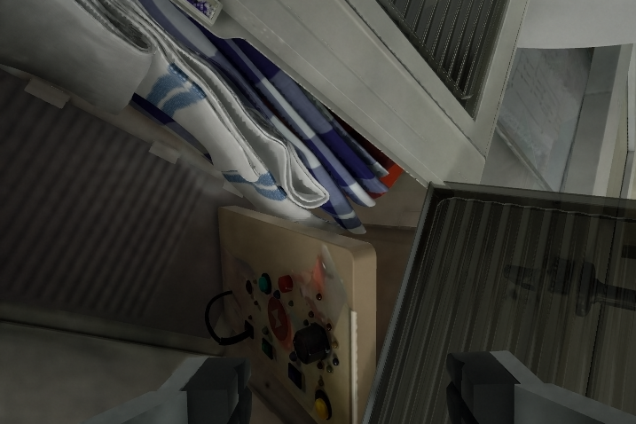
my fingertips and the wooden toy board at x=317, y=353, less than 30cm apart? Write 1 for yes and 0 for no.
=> 1
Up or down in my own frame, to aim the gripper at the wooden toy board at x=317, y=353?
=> To aim directly at the wooden toy board at x=317, y=353, the end effector must shift, in its own frame, down.
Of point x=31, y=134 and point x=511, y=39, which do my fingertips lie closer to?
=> The fingertips lie closer to one of point x=31, y=134 and point x=511, y=39: point x=511, y=39.
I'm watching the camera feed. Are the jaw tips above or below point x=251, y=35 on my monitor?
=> In the shot, the jaw tips are below point x=251, y=35.
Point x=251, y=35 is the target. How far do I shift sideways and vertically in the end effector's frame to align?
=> The alignment correction needed for point x=251, y=35 in the tool frame is 4.4cm to the left and 12.2cm up.
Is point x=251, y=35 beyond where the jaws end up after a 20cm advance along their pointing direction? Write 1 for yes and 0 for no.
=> 0
